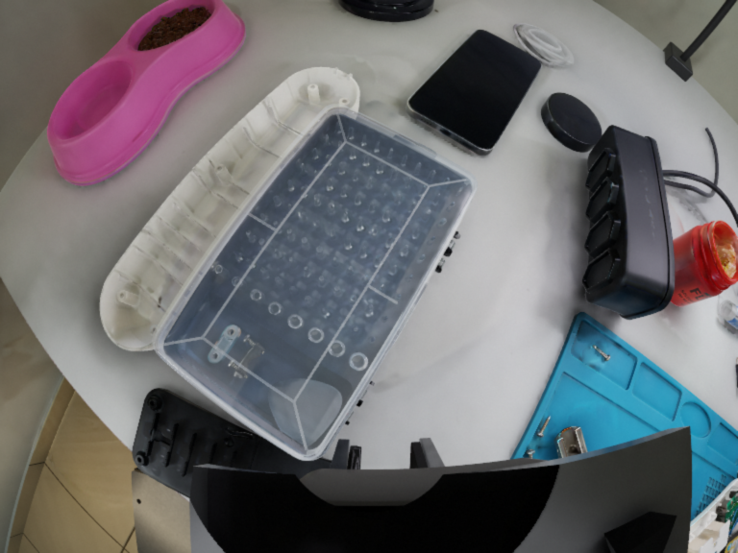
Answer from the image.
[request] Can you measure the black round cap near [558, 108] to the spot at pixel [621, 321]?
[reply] ~17.6cm
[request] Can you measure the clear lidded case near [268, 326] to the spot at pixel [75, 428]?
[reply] ~125.7cm
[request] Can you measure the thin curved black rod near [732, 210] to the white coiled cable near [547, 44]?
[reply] ~24.4cm
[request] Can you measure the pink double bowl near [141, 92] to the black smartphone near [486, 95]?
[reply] ~26.7cm
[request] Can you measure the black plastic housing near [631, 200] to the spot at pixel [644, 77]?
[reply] ~29.4cm
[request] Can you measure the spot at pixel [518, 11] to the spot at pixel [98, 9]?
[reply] ~70.7cm
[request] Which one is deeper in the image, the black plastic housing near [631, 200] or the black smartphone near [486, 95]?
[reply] The black smartphone
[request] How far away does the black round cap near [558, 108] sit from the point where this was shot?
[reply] ~23.8cm
